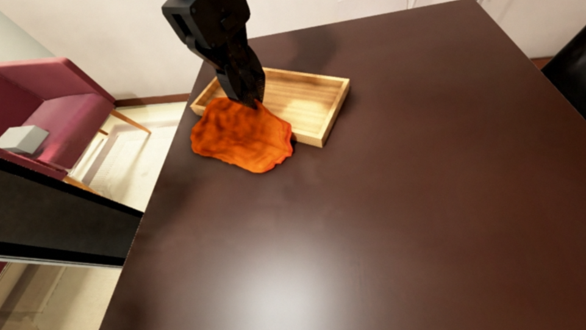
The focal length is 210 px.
Input: Need the camera-distance difference: the pale grey box at (13, 144) minus the wooden tray at (335, 108).
Output: 665 mm
Input: The point at (471, 51) vs the point at (448, 301), which is nearer the lens?
Output: the point at (448, 301)
Input: Do you think the point at (316, 98) or the point at (244, 285) is closer to the camera?
Output: the point at (244, 285)
Input: What's the length of the vector from the orange cloth at (256, 138) to the pale grey box at (13, 144)?
Output: 1442 mm
Input: At what distance from the camera does the orange cloth at (256, 138) appear?
Output: 383 mm
Input: What is the true 3D distance from the point at (244, 285) to the wooden tray at (335, 108)?
Output: 309 mm
